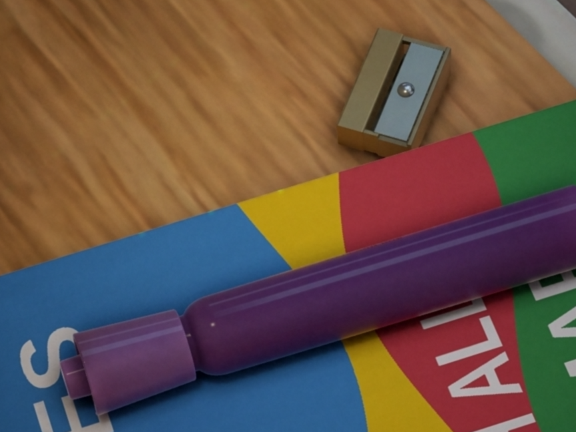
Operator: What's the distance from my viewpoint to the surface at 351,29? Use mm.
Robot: 655 mm
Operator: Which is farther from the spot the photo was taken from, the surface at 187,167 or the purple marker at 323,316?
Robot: the surface at 187,167
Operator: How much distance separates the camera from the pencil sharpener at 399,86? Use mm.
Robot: 630 mm
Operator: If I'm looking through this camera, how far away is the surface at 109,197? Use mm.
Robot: 628 mm
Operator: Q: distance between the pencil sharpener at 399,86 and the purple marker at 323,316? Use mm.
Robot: 100 mm
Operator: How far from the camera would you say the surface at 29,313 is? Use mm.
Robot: 566 mm
